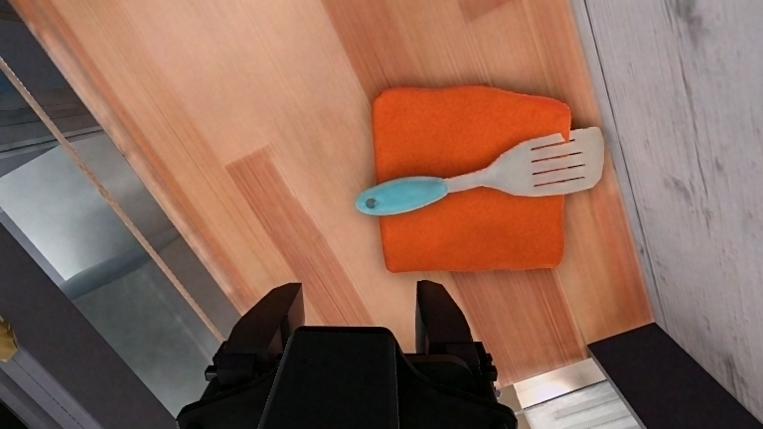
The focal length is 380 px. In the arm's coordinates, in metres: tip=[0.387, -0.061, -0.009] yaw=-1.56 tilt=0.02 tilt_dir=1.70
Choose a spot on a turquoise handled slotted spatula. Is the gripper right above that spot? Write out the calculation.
Turquoise handled slotted spatula: pixel (389, 199)
Spot straight below the gripper: (366, 242)
Error right in the image ≈ 0.014 m
Error up in the image ≈ 0.035 m
Image right, in the arm's axes = (cos(yaw), sin(yaw)) = (cos(-1.56), sin(-1.56)) = (0.011, -1.000)
Image up, in the arm's axes = (-sin(yaw), cos(yaw)) = (1.000, 0.011)
Move = error right × image right + error up × image up = 0.014 × (0.011, -1.000) + 0.035 × (1.000, 0.011) = (0.035, -0.014) m
Goal = tip + move = (0.387, -0.061) + (0.035, -0.014) = (0.422, -0.075) m
Distance to move = √(0.035² + (-0.014)²) = 0.038 m
Lined up (within 0.02 m)? 0.038 ≥ 0.02, so no
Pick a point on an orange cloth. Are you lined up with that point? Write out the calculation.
Orange cloth: pixel (446, 115)
Spot straight below the gripper: (366, 242)
Error right in the image ≈ 0.044 m
Error up in the image ≈ 0.078 m
Image right, in the arm's axes = (cos(yaw), sin(yaw)) = (cos(-1.56), sin(-1.56)) = (0.011, -1.000)
Image up, in the arm's axes = (-sin(yaw), cos(yaw)) = (1.000, 0.011)
Move = error right × image right + error up × image up = 0.044 × (0.011, -1.000) + 0.078 × (1.000, 0.011) = (0.078, -0.043) m
Goal = tip + move = (0.387, -0.061) + (0.078, -0.043) = (0.465, -0.104) m
Distance to move = √(0.078² + (-0.043)²) = 0.089 m
Lined up (within 0.02 m)? 0.089 ≥ 0.02, so no
